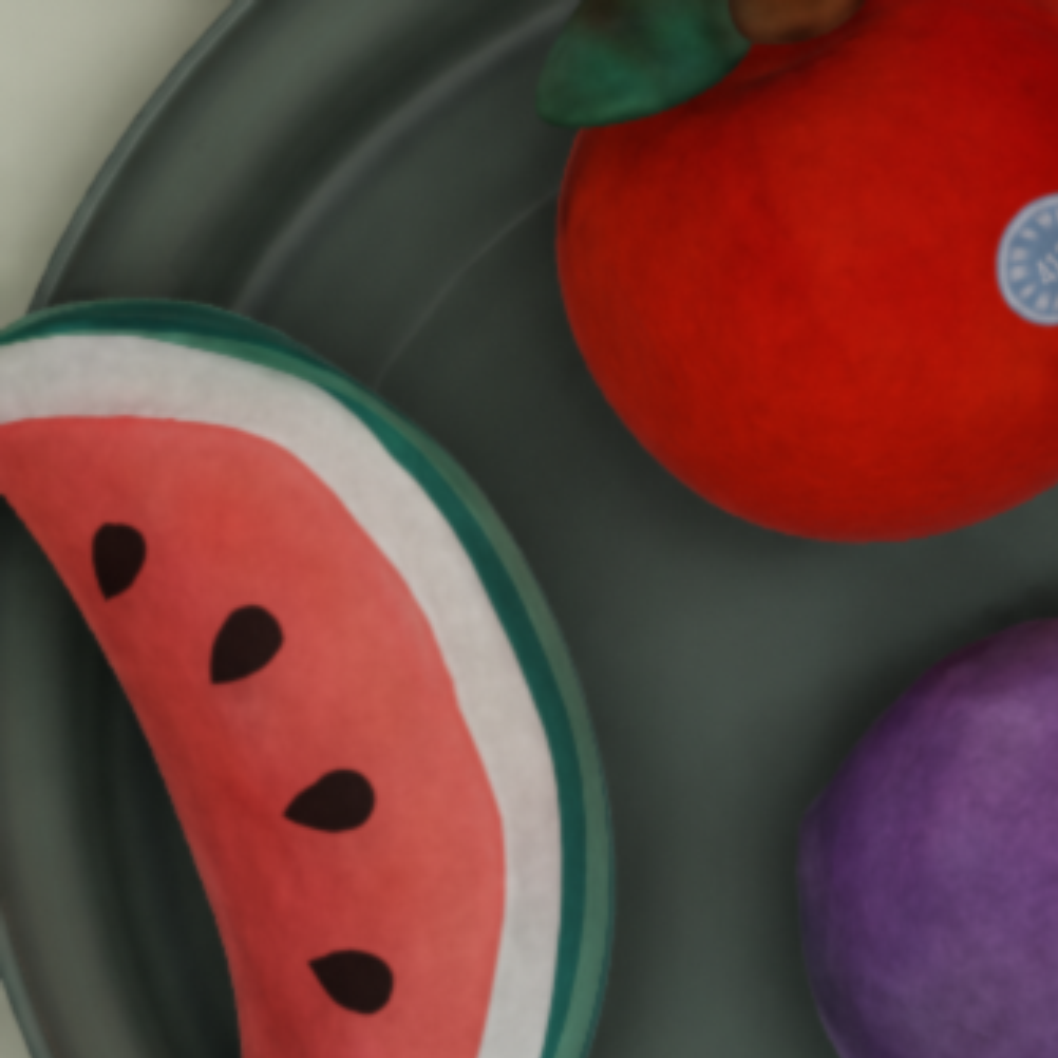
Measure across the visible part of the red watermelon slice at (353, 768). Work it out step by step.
True size ≈ 5.2 cm
Edges: (182, 826), (582, 693)
Size in pixels = √((582 - 182)² + (826 - 693)²) = 422 px
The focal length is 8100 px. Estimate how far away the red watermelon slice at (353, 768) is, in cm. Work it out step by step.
Distance from the camera = focal length × true size / size in pixels = 8100 × 5.2 / 422 = 99.8 cm
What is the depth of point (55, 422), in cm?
100.2
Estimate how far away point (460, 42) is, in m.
1.059
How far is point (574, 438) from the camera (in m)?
1.054
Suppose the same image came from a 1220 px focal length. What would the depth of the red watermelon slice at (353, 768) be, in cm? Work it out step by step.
Distance from the camera = focal length × true size / size in pixels = 1220 × 5.2 / 422 = 15.0 cm
